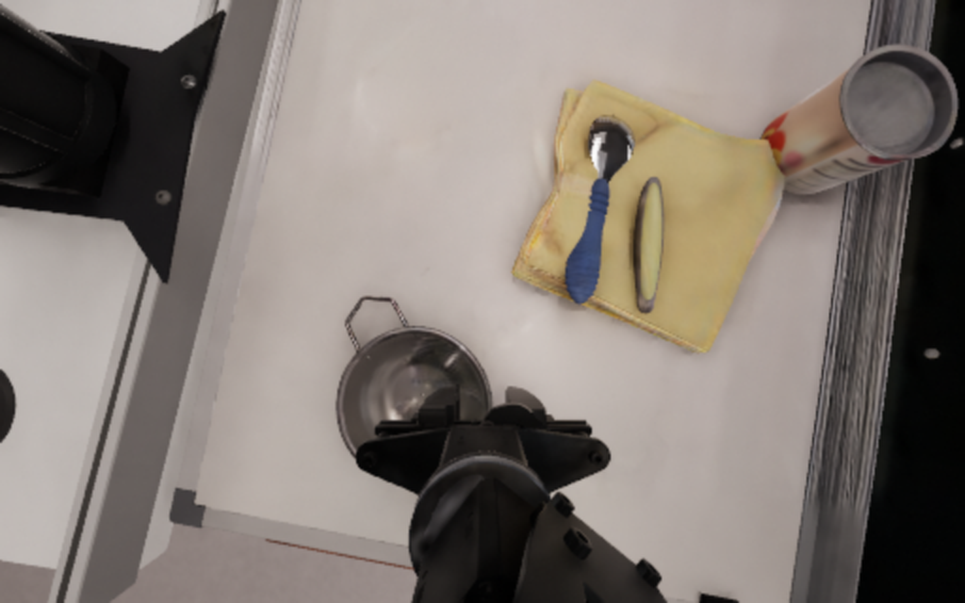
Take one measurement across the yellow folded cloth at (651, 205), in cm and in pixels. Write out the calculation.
Actual span ≈ 14.6 cm
Edges: (612, 316), (683, 117)
Span in the image = √((683 − 612)² + (316 − 117)²) = 211 px
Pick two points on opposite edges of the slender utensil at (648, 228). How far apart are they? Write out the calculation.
Actual span ≈ 9.0 cm
Edges: (648, 179), (648, 312)
Span in the image = 312 − 179 = 133 px
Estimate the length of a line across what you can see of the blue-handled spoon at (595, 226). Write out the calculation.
Actual span ≈ 12.9 cm
Edges: (582, 303), (615, 116)
Span in the image = √((615 − 582)² + (303 − 116)²) = 190 px
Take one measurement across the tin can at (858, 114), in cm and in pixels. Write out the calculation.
Actual span ≈ 6.0 cm
Edges: (840, 75), (884, 167)
Span in the image = √((884 − 840)² + (167 − 75)²) = 102 px
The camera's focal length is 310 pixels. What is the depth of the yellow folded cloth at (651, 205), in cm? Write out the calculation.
Distance = focal length × actual span ÷ span in the image = 310 × 14.6 ÷ 211 = 21.5 cm
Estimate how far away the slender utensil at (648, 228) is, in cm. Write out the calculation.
Distance = focal length × actual span ÷ span in the image = 310 × 9.0 ÷ 133 = 21.0 cm
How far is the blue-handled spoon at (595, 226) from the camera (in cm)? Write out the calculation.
Distance = focal length × actual span ÷ span in the image = 310 × 12.9 ÷ 190 = 21.0 cm
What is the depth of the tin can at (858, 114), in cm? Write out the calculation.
Distance = focal length × actual span ÷ span in the image = 310 × 6.0 ÷ 102 = 18.2 cm
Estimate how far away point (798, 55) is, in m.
0.235
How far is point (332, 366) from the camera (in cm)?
22.8
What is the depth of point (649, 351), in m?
0.227
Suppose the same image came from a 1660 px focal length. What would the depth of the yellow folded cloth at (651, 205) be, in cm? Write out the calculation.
Distance = focal length × actual span ÷ span in the image = 1660 × 14.6 ÷ 211 = 114.9 cm
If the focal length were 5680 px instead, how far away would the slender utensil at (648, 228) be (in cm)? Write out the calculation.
Distance = focal length × actual span ÷ span in the image = 5680 × 9.0 ÷ 133 = 384.4 cm
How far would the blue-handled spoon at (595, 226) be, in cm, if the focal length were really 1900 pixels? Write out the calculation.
Distance = focal length × actual span ÷ span in the image = 1900 × 12.9 ÷ 190 = 129.0 cm
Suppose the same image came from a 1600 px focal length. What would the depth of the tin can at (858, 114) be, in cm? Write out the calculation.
Distance = focal length × actual span ÷ span in the image = 1600 × 6.0 ÷ 102 = 94.1 cm
